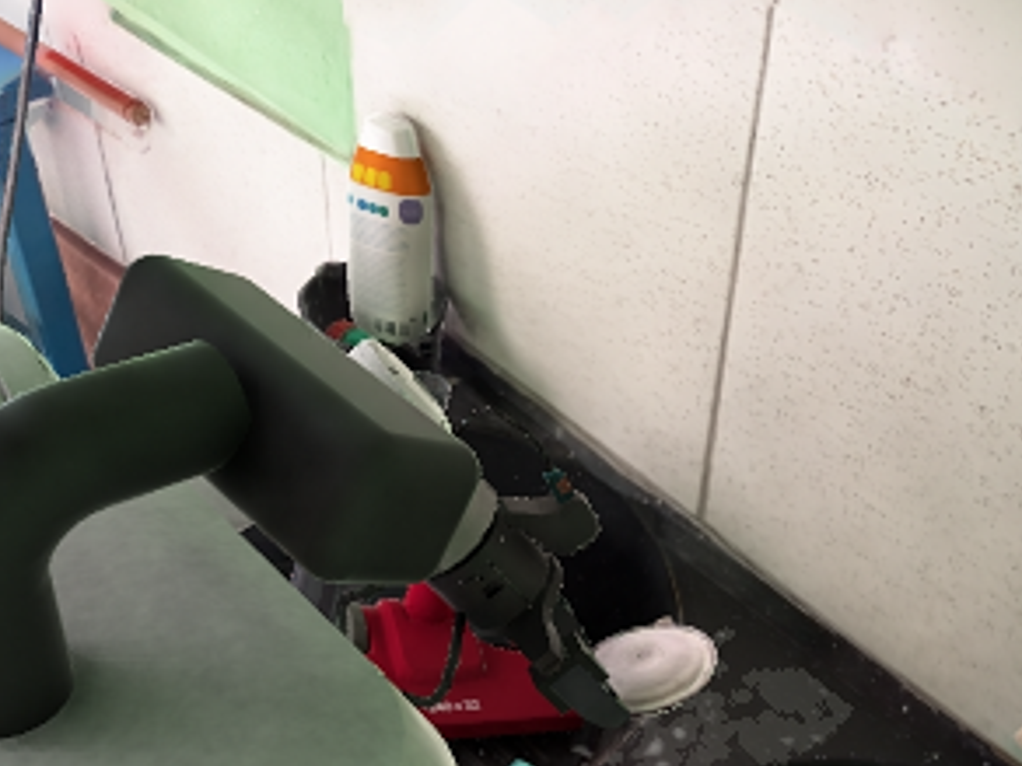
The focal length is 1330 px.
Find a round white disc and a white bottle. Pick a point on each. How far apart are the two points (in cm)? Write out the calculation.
Round white disc: at (659, 659), depth ≈ 93.9 cm
White bottle: at (397, 208), depth ≈ 121.4 cm
Difference in the image plane ≈ 45.6 cm
Depth difference = 121.4 − 93.9 = 27.5 cm
Total distance = √(difference in the image plane² + depth difference²) = √(45.6² + 27.5²) = 53.3 cm
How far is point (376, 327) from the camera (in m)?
1.285
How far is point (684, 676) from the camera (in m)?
0.923
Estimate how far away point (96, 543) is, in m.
0.404
